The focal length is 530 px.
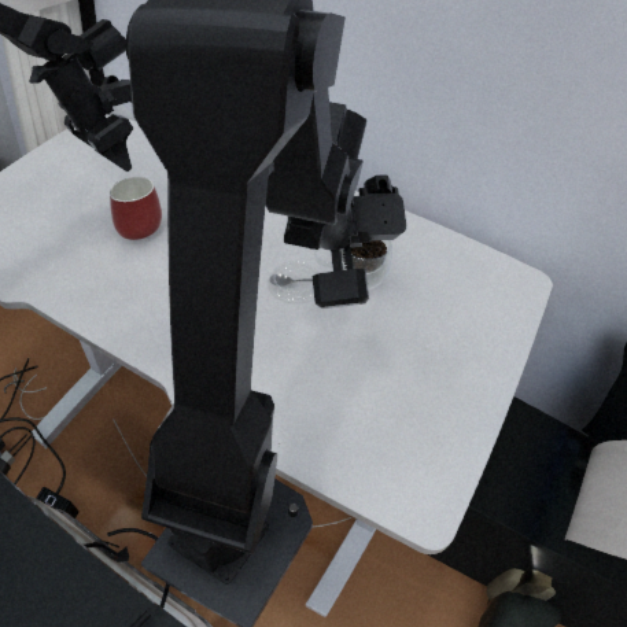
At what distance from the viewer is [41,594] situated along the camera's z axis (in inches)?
14.68

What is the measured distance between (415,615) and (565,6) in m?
1.342

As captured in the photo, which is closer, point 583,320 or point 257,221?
point 257,221

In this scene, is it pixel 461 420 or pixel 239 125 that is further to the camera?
pixel 461 420

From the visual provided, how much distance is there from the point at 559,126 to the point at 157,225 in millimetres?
711

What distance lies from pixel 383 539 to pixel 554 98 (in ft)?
3.689

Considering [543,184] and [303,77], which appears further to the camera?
[543,184]

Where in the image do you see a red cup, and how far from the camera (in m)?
(131, 205), 0.864 m

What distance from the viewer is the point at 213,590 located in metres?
0.379

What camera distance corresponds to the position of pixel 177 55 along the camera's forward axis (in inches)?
7.47

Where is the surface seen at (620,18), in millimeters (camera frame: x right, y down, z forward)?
(440, -453, 611)

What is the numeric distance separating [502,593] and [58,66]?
4.548 feet

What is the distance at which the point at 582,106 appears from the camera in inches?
28.88

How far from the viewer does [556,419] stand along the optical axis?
1174 millimetres

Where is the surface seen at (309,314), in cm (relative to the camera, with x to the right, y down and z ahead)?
(-0.6, 0.2, 82.6)

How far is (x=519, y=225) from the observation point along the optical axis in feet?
3.074

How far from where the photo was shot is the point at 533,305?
88.4 cm

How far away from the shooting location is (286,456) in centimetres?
65.7
